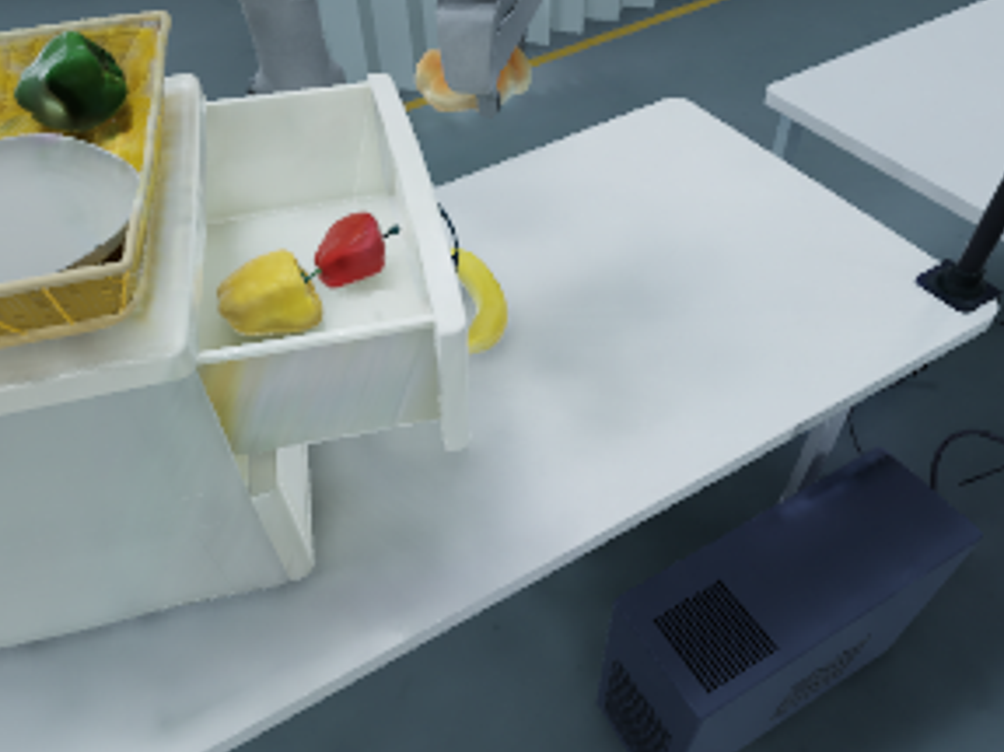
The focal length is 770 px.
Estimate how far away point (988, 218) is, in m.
0.86
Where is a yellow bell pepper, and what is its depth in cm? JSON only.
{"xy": [278, 309], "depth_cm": 72.6}
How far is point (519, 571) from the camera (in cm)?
74.1
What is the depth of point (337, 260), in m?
0.76
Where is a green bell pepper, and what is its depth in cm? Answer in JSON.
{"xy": [64, 71], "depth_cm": 65.3}
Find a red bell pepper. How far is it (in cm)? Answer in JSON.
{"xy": [358, 257], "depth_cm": 76.6}
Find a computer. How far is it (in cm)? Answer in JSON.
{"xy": [799, 638], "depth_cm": 99.7}
